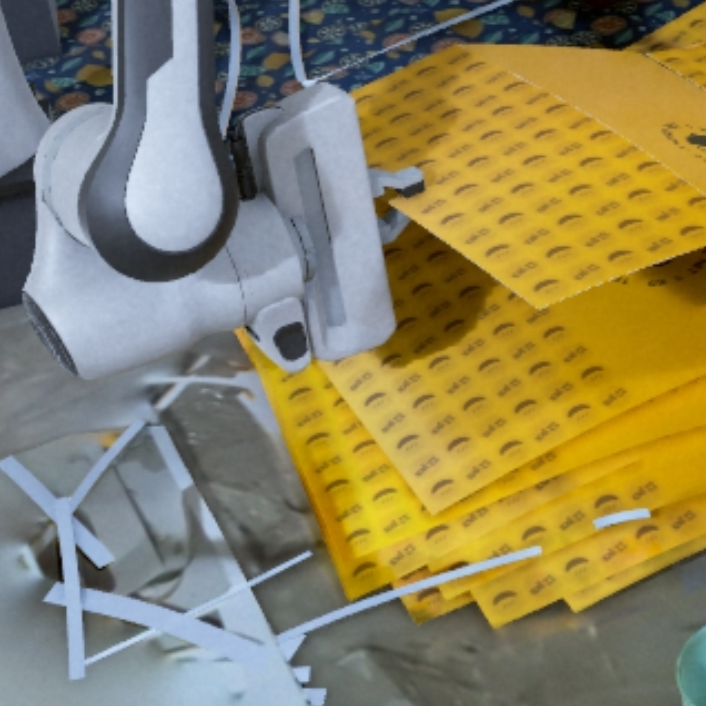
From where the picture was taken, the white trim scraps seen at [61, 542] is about 147 cm away.
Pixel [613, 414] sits 144 cm from the camera.
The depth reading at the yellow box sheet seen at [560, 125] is 144 cm.
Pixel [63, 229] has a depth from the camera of 127 cm.
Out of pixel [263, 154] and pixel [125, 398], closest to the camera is pixel [263, 154].
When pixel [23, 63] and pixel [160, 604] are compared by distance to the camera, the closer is pixel [160, 604].
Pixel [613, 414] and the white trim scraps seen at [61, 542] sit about 43 cm from each other.
